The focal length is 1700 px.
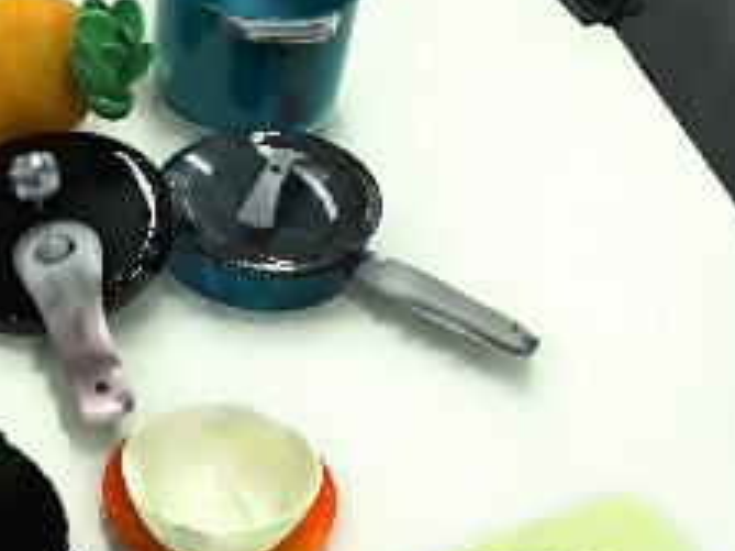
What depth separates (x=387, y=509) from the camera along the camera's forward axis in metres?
0.748

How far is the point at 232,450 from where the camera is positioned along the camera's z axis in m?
0.739

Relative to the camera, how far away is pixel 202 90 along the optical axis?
0.918m

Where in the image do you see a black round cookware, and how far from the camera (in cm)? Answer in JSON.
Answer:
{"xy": [18, 272], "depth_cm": 78.9}

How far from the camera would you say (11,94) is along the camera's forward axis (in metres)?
0.849

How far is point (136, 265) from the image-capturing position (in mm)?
794

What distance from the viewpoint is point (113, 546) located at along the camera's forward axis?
708mm

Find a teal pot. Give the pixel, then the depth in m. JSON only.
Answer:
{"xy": [278, 31], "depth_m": 0.881}

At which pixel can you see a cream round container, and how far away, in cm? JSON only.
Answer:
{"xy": [196, 476], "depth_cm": 73.6}

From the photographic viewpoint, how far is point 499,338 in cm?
81.3

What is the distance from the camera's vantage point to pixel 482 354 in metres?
0.837
